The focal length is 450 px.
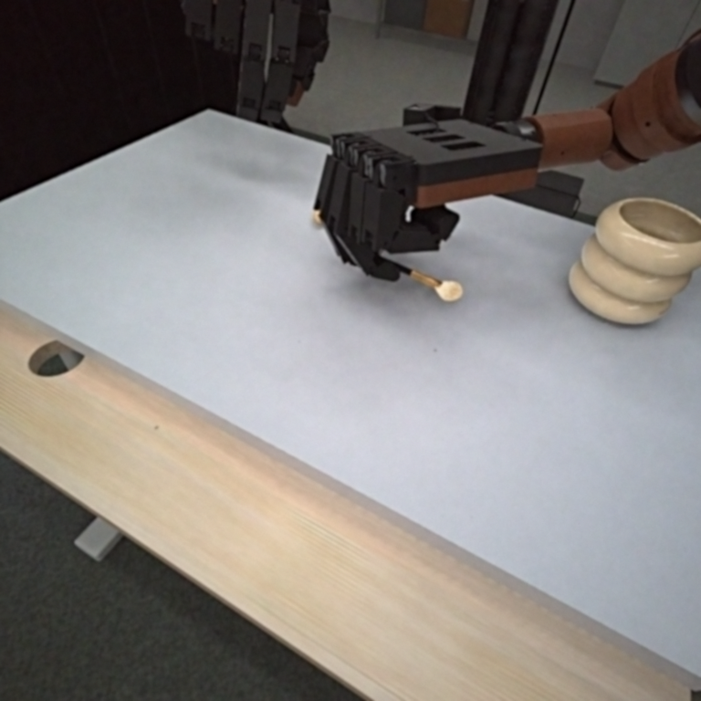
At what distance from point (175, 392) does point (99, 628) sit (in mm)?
686

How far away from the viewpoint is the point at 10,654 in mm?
767

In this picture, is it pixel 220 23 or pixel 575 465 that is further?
pixel 220 23

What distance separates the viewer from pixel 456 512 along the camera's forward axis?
12.97 inches

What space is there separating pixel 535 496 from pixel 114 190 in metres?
0.614

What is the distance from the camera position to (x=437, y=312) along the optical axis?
1.565ft

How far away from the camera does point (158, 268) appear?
49.5 cm

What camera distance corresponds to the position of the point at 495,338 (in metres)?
0.457

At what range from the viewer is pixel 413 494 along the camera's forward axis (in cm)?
33.7

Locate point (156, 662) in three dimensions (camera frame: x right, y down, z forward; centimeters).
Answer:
(-33.3, 53.4, 77.4)

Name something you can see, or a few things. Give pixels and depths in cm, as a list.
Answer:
- cream ribbed container (613, 260): 44.8 cm

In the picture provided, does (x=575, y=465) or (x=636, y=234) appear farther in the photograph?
(x=636, y=234)

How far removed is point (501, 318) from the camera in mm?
478

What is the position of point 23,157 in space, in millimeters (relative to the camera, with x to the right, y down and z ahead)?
(-971, -573, 1339)

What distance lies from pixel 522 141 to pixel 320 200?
0.604 ft

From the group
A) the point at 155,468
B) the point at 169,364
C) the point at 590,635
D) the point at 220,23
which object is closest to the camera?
the point at 590,635

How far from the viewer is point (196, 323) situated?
442 millimetres

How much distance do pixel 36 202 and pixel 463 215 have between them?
551mm
